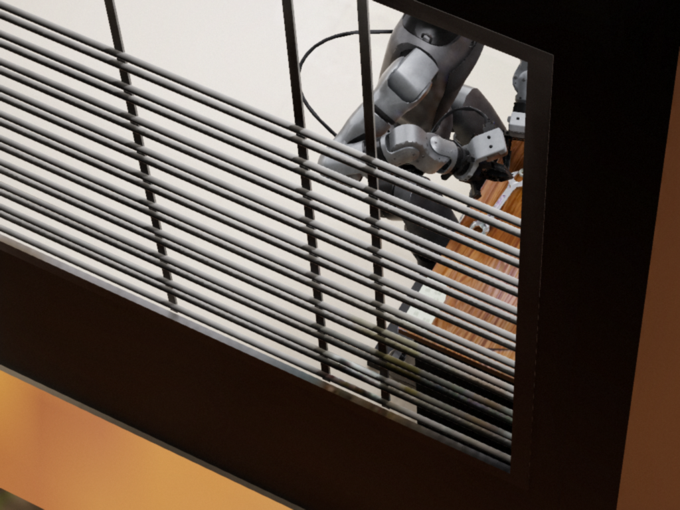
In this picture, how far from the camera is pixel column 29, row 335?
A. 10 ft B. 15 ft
B.
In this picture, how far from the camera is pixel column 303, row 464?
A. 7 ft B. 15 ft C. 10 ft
B.
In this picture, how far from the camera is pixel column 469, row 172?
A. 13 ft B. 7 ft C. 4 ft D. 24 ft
A.
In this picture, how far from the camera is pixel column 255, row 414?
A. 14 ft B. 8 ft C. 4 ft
A.
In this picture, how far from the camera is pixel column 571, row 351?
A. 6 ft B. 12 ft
B.
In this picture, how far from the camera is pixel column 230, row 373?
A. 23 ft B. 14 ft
B.
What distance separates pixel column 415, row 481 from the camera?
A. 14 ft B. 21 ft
A.
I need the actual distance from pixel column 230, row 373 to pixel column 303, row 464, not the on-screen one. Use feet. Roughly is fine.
1 ft
